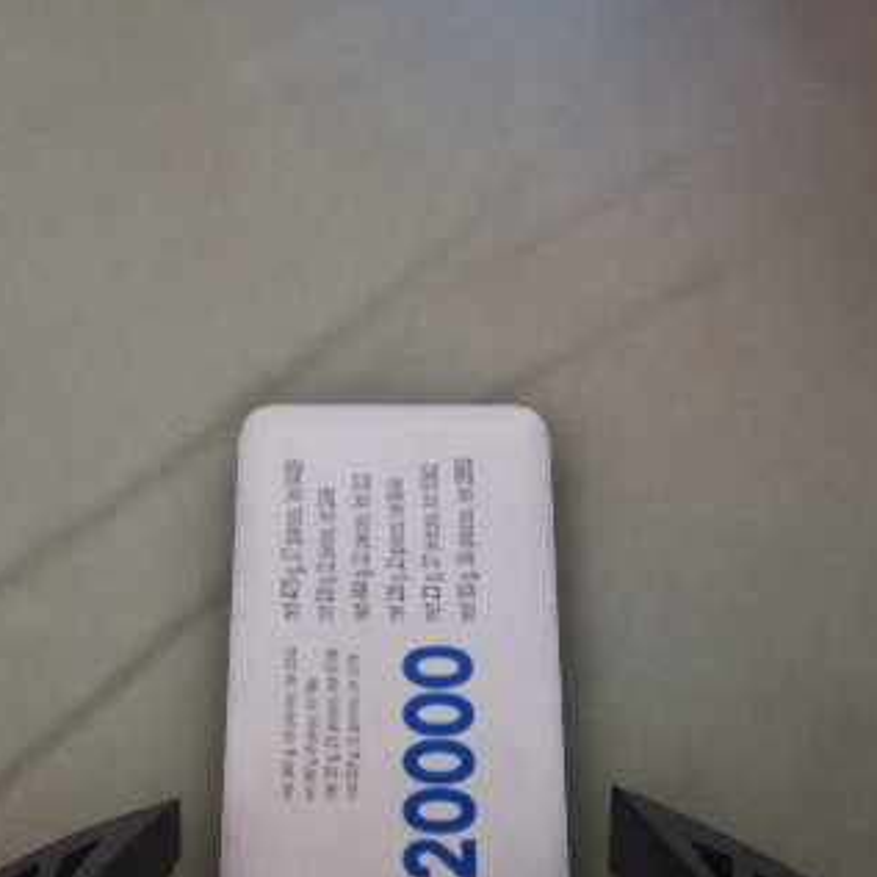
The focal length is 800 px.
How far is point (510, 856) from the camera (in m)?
0.150
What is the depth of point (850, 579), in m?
0.188
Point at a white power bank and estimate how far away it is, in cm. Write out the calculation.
Pixel: (421, 527)
Edges: (230, 675), (558, 675)
Apparent span = 558 - 230 = 328 px
Physical span: about 6.5 cm
Depth = focal length * physical span / apparent span = 800 * 6.5 / 328 = 15.9 cm
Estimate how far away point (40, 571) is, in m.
0.189
